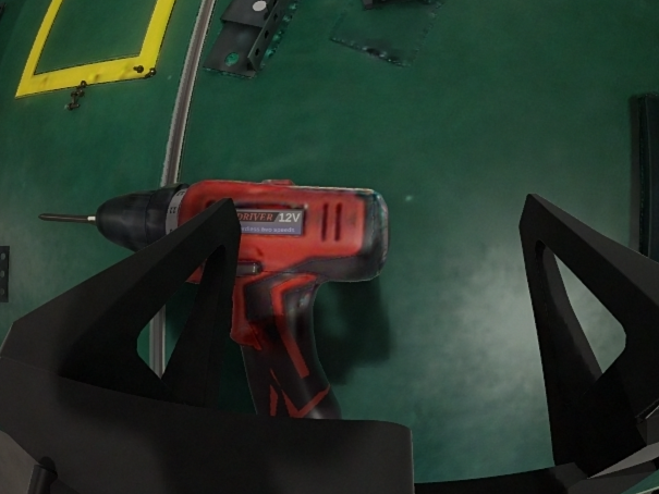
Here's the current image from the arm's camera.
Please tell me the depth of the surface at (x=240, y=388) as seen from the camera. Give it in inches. About 9.9 inches
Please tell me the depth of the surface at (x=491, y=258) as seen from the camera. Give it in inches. About 9.4 inches
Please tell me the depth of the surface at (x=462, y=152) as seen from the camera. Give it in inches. About 9.7 inches
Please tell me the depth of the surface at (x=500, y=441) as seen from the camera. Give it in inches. About 8.9 inches
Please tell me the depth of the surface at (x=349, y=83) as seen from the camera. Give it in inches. About 10.3 inches
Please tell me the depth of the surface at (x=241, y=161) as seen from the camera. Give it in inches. About 10.5 inches
